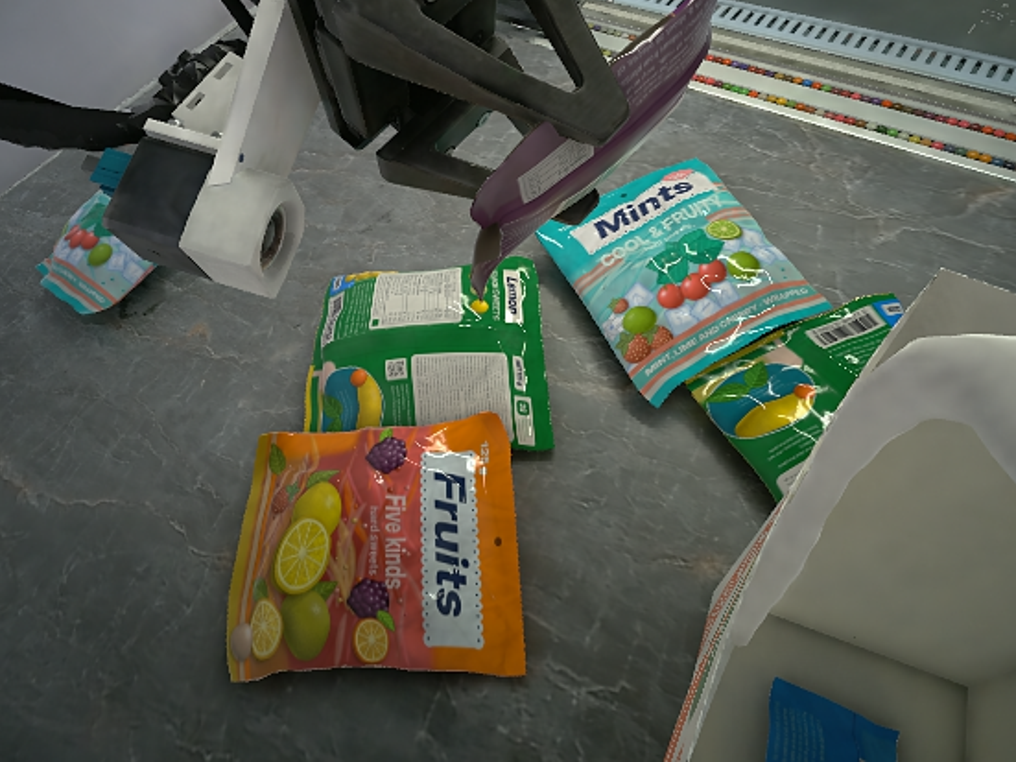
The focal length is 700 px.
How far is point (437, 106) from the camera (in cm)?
25.9
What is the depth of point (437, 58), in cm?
18.6
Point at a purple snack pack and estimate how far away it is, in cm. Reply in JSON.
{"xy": [683, 41], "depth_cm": 21.4}
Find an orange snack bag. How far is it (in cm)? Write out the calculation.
Position in the image: (377, 554)
Edges: (238, 549), (518, 543)
Apparent size = √((518 - 238)² + (549 - 543)²) = 280 px
Physical size ≈ 15.5 cm
Distance from the camera = focal length × physical size / apparent size = 700 × 15.5 / 280 = 38.8 cm
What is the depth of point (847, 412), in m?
0.047
